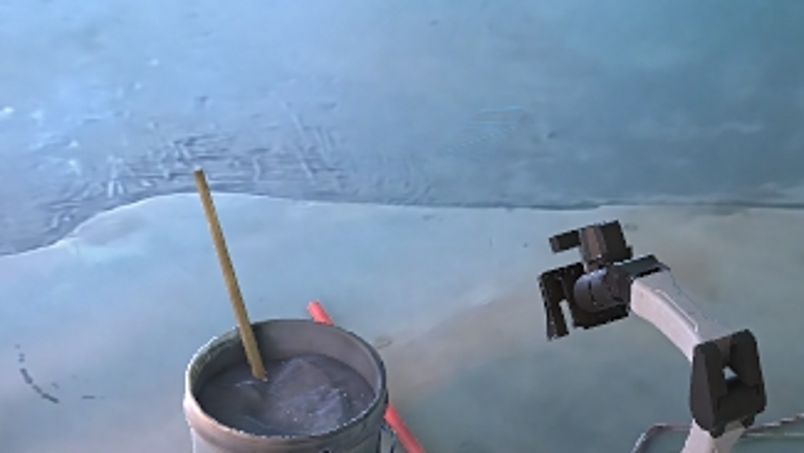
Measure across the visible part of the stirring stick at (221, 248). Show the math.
True span: about 32.0 cm
Edge pixels: (198, 171), (260, 378)
Span in the image = sqrt((260 - 198)^2 + (378 - 171)^2) = 216 px
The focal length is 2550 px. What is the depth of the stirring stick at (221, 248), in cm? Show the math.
Distance = focal length * true span / span in the image = 2550 * 32.0 / 216 = 377.8 cm
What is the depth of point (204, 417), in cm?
360.4
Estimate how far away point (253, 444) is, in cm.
357.7
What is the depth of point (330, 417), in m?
3.689
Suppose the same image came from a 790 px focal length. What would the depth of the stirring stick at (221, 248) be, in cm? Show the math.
Distance = focal length * true span / span in the image = 790 * 32.0 / 216 = 117.0 cm
